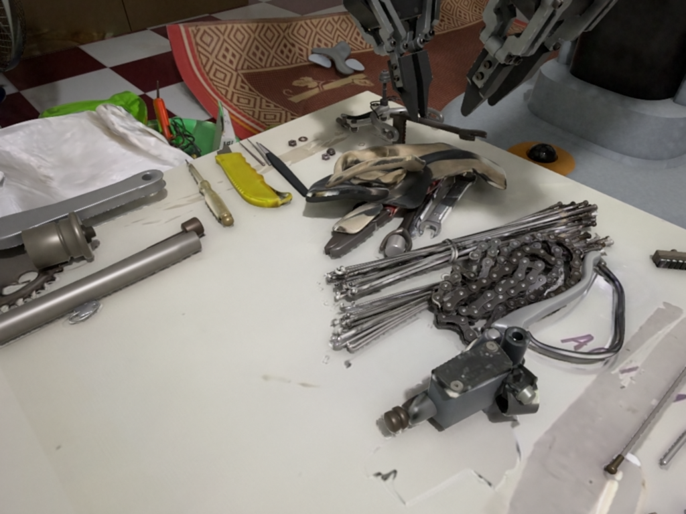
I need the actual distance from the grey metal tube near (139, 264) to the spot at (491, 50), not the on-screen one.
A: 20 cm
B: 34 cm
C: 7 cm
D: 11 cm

B

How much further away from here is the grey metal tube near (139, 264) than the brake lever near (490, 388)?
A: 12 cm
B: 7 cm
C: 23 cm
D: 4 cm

A

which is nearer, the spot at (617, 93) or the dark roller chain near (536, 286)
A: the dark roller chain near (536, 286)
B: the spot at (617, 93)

A

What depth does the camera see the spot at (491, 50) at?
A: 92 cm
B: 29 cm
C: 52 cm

B

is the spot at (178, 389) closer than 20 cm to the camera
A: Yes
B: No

B

